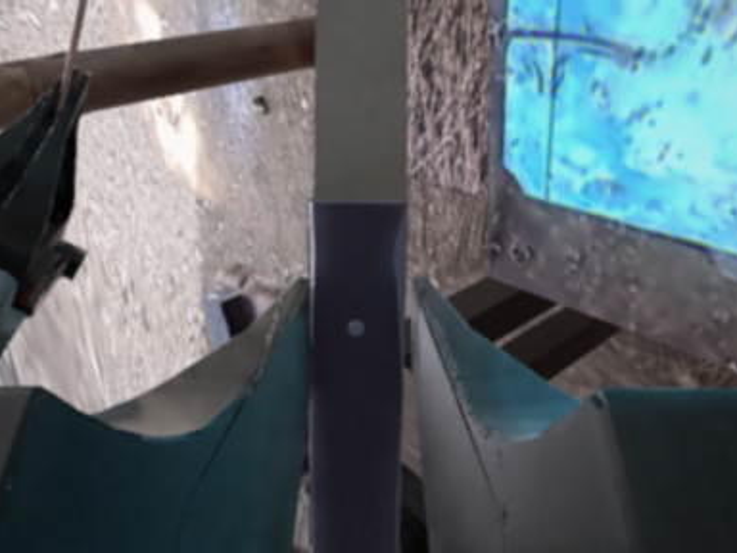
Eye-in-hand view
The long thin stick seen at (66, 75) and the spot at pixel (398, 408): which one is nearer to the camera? The spot at pixel (398, 408)
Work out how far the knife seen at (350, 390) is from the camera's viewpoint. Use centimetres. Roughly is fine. 14 cm
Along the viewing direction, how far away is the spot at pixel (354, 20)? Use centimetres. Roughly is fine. 13 cm
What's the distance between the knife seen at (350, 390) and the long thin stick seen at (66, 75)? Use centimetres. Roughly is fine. 27 cm
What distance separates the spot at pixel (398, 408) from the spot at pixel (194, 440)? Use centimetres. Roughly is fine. 8 cm
